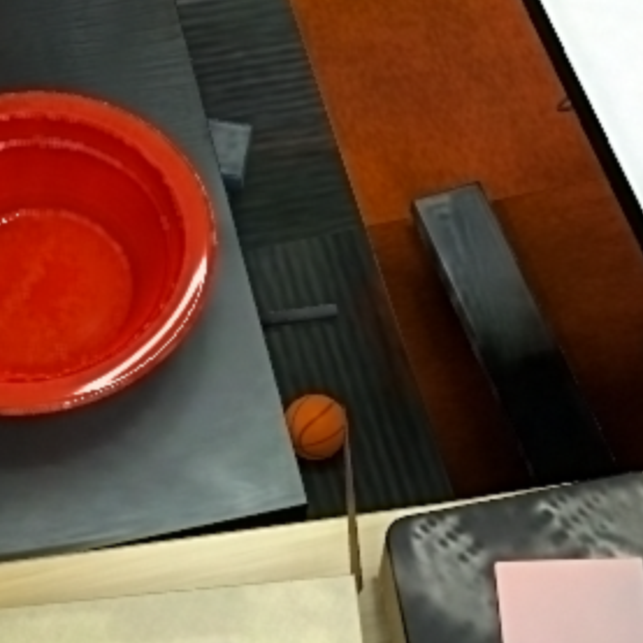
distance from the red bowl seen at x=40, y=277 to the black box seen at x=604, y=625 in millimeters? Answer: Around 331 millimeters.
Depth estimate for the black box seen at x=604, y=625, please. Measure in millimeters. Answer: Around 686 millimeters.
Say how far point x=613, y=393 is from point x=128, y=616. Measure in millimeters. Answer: Around 1028 millimeters.
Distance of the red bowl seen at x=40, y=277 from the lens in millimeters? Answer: Around 833 millimeters.
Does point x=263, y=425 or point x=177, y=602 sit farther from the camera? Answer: Point x=263, y=425.
